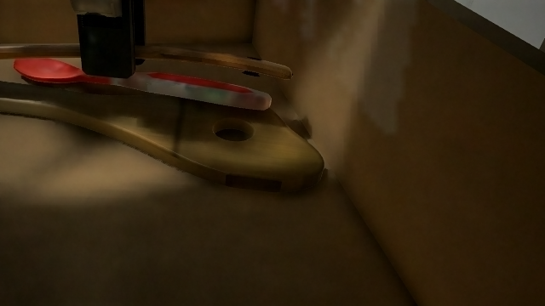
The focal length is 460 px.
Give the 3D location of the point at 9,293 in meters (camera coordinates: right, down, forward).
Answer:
(-0.083, 0.045, 0.144)

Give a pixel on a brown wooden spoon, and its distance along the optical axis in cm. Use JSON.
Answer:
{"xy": [226, 61], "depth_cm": 20.3}

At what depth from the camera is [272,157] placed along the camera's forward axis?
8.12 inches

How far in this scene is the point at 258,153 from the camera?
20.7cm

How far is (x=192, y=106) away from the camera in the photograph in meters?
0.231

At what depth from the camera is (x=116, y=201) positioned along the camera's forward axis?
0.183 metres

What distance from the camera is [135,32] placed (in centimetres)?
21.4

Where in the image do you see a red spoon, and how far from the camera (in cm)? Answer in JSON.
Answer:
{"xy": [51, 65], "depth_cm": 25.9}

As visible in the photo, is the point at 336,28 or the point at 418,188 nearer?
the point at 418,188

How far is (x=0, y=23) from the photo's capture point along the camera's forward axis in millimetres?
271

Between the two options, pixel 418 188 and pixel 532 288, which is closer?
pixel 532 288

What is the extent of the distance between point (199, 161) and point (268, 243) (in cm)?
4.8

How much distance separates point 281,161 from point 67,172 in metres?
0.092

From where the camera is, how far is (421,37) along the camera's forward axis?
148 millimetres

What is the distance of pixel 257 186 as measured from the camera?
0.200 meters

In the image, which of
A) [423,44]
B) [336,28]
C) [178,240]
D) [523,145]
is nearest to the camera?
[523,145]

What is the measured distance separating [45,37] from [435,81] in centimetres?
24.4

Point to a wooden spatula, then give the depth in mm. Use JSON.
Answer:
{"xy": [176, 124], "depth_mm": 216}

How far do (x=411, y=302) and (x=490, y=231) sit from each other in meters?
0.049

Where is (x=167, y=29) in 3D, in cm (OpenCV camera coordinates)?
(-7.0, -8.3, 30.4)
